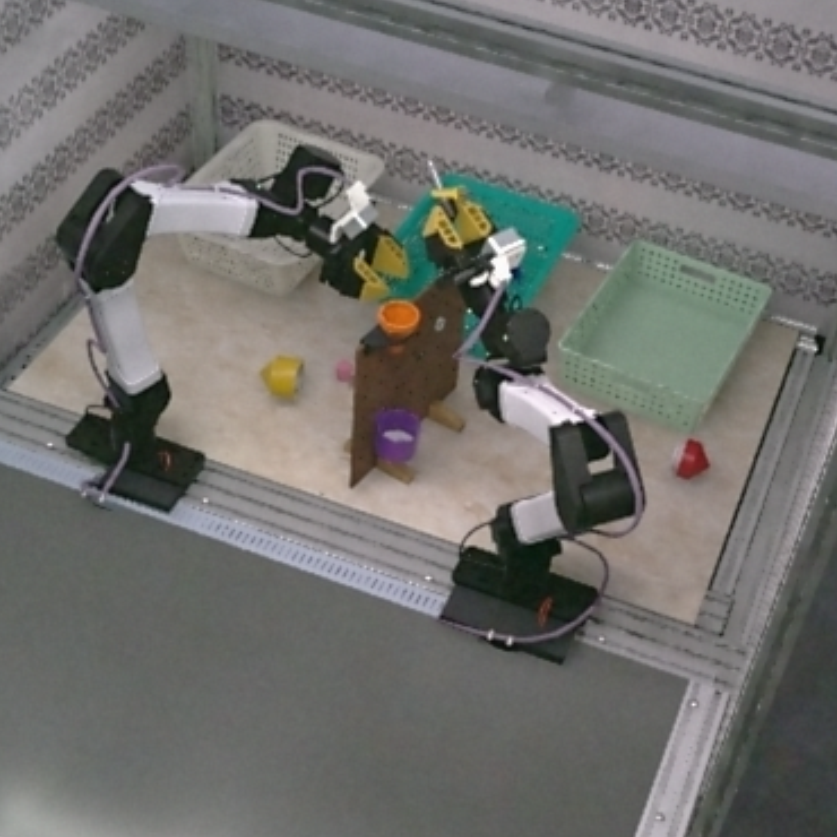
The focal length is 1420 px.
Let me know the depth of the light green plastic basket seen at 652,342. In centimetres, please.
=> Around 237 cm.
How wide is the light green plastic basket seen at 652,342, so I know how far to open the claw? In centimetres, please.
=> Looks like 26 cm.
